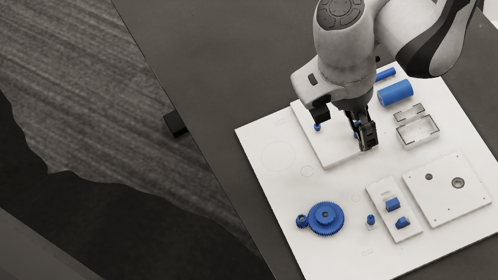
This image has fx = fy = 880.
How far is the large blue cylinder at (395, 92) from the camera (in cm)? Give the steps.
True size ≈ 6.3 cm
Opposite edges: (378, 100), (411, 86)
Size in the image = sqrt((411 - 378)^2 + (100 - 86)^2) = 36 px
Depth = focal length * true size / size in the image = 880 * 6.3 / 36 = 154.0 cm
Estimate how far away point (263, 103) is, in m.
1.654
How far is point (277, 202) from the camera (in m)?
1.535
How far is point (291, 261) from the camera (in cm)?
148.2
